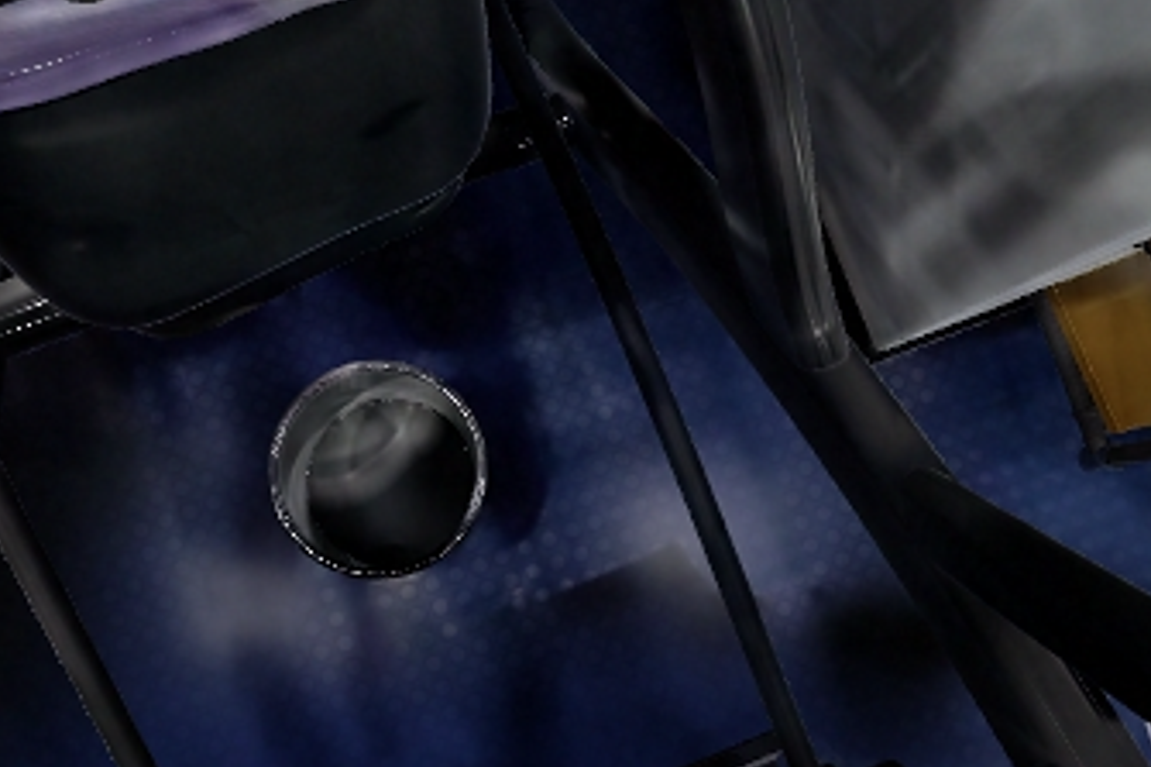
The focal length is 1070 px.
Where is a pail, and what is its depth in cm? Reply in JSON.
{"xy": [410, 500], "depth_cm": 141.2}
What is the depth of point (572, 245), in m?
1.468
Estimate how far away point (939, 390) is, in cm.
147.8
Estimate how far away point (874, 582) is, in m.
1.443
